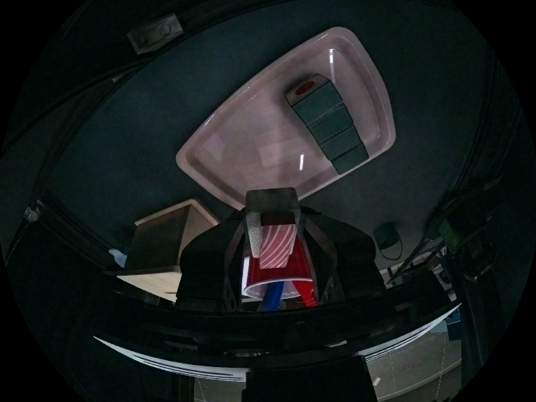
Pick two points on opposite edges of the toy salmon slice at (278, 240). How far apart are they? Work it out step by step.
Real span ~ 2.5 cm
Endpoints: (259, 240), (292, 240)
Apparent span = 292 - 259 = 33 px
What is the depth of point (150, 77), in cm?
12.2
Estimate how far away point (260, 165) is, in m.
0.209
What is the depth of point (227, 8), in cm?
7.9
